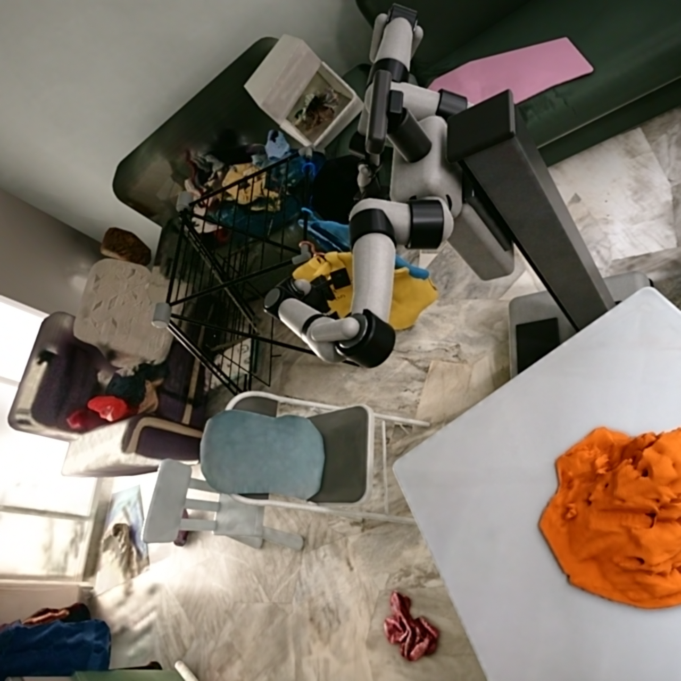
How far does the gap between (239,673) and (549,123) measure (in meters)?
2.699

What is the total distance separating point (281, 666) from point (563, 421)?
1.785 meters

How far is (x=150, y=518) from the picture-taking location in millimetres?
2044

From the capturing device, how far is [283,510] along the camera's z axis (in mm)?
2447

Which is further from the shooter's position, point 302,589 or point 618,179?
point 302,589

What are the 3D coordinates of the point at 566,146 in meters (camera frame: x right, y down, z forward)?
(0.976, -0.840, 2.105)

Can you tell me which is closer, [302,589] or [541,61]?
[541,61]

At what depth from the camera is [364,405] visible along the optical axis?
1846 millimetres

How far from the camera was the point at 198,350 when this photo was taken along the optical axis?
2311mm

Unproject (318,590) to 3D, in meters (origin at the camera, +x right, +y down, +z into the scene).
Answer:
(-0.097, 1.103, 2.146)

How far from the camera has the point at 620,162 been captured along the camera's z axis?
204.0 centimetres

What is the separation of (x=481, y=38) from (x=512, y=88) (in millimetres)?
429

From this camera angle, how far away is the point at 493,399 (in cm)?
119.5

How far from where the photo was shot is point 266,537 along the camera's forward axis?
217.0cm

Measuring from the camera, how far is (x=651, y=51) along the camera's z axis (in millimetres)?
1641

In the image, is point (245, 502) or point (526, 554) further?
point (245, 502)

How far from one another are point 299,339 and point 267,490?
127.9 centimetres
